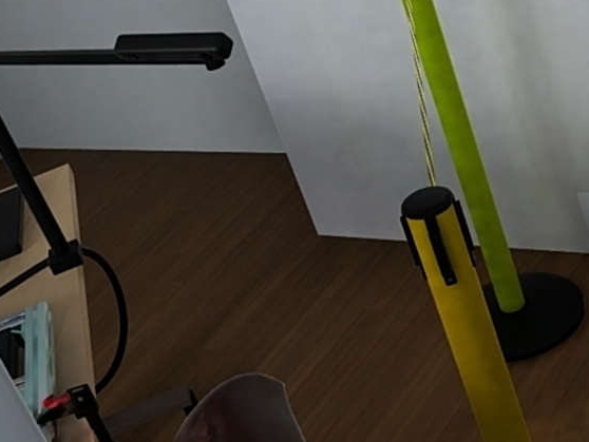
(1) The barrier post at (x=488, y=395): less than 230 cm from camera?
[A] Yes
[B] No
Solution: [A]
(2) How much distance separates the camera from the spot at (x=19, y=326)?
[A] 120 cm
[B] 222 cm
Solution: [B]
(3) Where along the depth axis is the spot at (x=211, y=340), counting from the camera?
[A] 944 cm
[B] 571 cm
[C] 209 cm
[D] 346 cm
Solution: [D]
(4) How far is the spot at (x=59, y=233) from the barrier post at (x=488, y=395)?
[A] 104 cm
[B] 204 cm
Solution: [A]
(5) How far back from the lens is the spot at (x=582, y=15)?
[A] 279 cm
[B] 116 cm
[C] 180 cm
[D] 74 cm
Solution: [A]
